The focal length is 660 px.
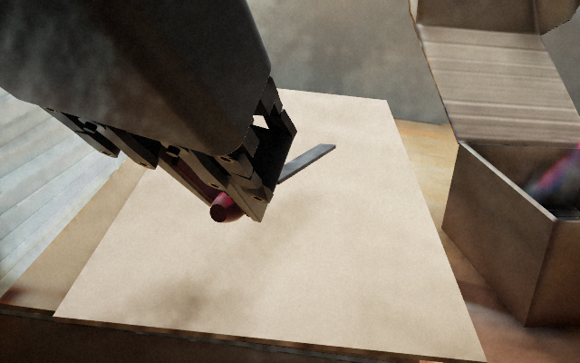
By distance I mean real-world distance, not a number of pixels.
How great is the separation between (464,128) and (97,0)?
52.8cm

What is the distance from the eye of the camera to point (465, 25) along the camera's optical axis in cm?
71.6

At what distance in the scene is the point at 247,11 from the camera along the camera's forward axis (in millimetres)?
185

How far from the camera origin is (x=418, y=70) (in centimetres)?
103.0

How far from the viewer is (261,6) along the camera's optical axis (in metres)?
1.039

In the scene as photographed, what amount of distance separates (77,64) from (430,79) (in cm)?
91.7

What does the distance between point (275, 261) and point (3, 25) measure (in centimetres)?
23.9

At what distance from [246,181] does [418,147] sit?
64.2cm

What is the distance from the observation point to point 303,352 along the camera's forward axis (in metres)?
0.311

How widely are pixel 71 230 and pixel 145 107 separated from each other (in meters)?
0.230

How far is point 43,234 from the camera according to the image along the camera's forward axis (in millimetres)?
431

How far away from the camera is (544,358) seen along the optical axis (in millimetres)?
457

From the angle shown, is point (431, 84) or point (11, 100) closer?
point (11, 100)

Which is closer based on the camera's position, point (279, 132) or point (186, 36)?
point (186, 36)

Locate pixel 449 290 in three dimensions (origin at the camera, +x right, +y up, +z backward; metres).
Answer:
(0.088, -0.060, -0.362)

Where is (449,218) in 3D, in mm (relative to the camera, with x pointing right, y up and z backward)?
(149, -34, -619)

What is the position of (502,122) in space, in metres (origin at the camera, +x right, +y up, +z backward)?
(0.203, 0.057, -0.630)

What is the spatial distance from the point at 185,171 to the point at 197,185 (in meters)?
0.018

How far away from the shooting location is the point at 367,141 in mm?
590

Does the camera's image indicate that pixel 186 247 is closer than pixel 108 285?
No

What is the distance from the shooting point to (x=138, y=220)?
1.316 feet

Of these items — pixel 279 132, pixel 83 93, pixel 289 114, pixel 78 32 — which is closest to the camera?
pixel 78 32

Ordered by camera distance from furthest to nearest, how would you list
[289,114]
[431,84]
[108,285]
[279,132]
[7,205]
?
[431,84]
[289,114]
[7,205]
[108,285]
[279,132]
